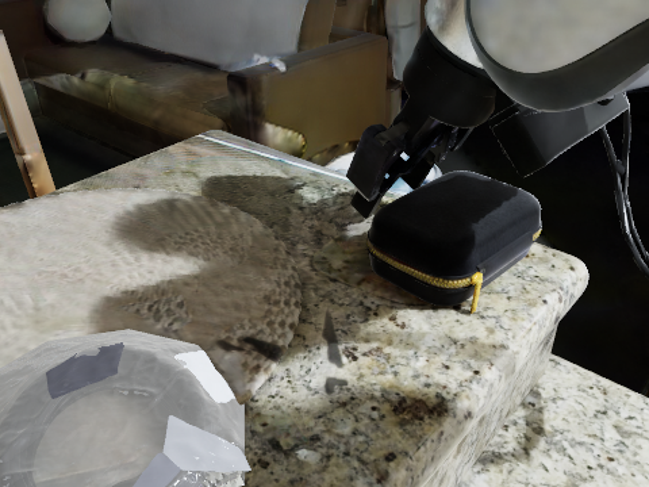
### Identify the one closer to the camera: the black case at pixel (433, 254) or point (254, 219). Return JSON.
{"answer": "black case at pixel (433, 254)"}

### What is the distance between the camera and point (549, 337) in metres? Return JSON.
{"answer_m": 0.549}

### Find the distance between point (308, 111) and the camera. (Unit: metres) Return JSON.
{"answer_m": 2.504}

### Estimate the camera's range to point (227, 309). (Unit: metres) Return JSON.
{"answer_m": 0.476}

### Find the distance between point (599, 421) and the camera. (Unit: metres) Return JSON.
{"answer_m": 0.533}

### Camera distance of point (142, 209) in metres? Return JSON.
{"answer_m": 0.611}

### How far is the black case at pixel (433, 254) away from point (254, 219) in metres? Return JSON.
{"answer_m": 0.201}

